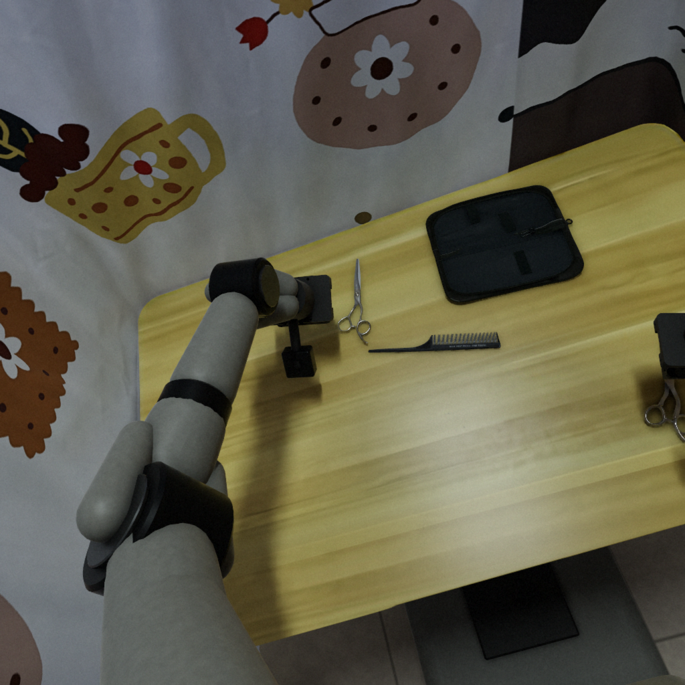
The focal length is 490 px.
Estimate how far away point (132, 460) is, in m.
0.353
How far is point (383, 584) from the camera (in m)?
0.631
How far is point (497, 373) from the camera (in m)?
0.717
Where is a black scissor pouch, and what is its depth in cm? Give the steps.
Position in the image: (474, 254)
Edge pixels: (435, 260), (568, 227)
Apparent size = √((568 − 435)² + (260 − 227)²) = 137 px
Real size ≈ 21.4 cm
Distance from the camera = focal length × real size ÷ apparent size = 490 × 21.4 ÷ 137 = 76.5 cm
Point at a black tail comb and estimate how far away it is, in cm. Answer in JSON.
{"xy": [446, 347], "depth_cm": 74.8}
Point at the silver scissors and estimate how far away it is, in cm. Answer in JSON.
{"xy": [358, 296], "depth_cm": 82.1}
